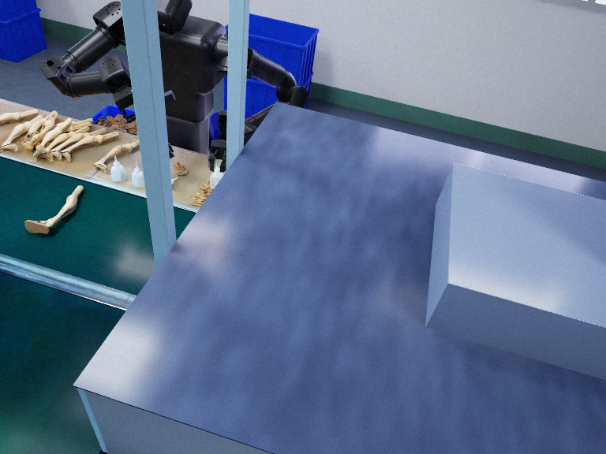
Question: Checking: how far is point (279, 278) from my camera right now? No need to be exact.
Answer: 104 cm

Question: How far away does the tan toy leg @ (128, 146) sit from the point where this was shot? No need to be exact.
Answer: 178 cm

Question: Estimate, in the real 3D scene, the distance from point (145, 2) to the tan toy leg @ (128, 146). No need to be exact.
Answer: 116 cm

